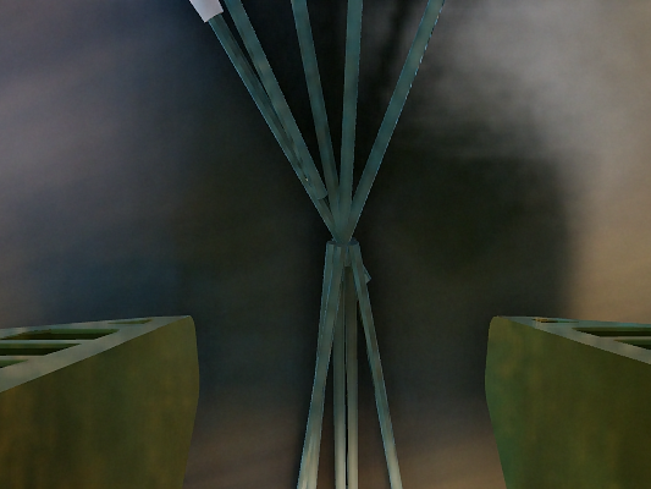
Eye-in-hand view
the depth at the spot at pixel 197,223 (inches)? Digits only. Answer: 4.1
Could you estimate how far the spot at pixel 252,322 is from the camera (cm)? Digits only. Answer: 11.1
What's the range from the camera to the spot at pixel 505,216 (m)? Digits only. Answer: 0.103
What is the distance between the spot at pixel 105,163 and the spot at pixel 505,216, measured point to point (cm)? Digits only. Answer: 7.0
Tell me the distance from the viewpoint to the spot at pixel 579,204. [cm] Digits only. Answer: 10.2
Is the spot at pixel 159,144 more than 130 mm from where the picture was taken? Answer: no
